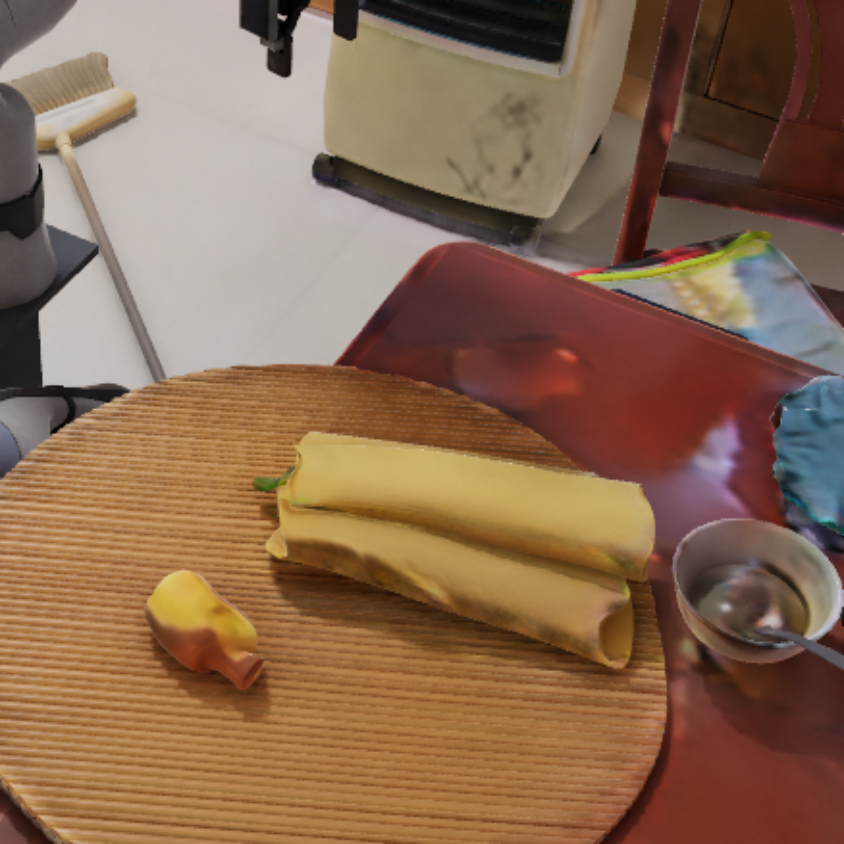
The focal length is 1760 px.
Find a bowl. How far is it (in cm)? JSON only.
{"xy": [771, 565], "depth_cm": 122.9}
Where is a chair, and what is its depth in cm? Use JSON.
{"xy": [800, 155], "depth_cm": 187.6}
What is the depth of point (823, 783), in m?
1.138
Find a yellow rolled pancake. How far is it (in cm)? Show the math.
Location: (507, 540)
Edges: (252, 482), (645, 580)
Size in the image = sqrt((645 - 252)^2 + (580 - 482)^2) = 405 px
Actual size ≈ 28.0 cm
Depth = focal length * actual size / size in the image = 1760 * 28.0 / 405 = 121.7 cm
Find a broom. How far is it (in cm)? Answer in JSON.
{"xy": [79, 106], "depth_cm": 281.0}
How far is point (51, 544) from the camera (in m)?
1.236
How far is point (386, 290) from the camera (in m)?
2.587
